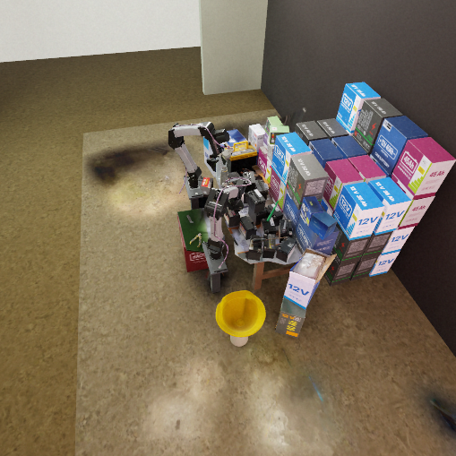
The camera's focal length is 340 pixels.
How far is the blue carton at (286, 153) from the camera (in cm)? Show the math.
Real span ≈ 25.1 cm
Edges: (274, 169), (299, 137)
Apparent span = √((299 − 274)² + (169 − 137)²) = 41 px
Depth = focal length × real span / apparent span = 340 × 25.1 / 41 = 208.1 cm
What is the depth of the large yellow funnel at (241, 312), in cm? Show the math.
Real span ≈ 26.0 cm
Edges: (223, 331), (257, 297)
Apparent span = √((257 − 223)² + (331 − 297)²) = 48 px
Depth = focal length × real span / apparent span = 340 × 26.0 / 48 = 184.2 cm
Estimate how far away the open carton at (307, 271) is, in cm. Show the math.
Real span ≈ 31.1 cm
Edges: (291, 301), (319, 251)
Apparent span = √((319 − 291)² + (301 − 251)²) = 57 px
Depth = focal length × real span / apparent span = 340 × 31.1 / 57 = 185.5 cm
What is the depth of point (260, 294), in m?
2.17
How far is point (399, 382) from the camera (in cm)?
181.9
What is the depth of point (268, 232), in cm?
196.4
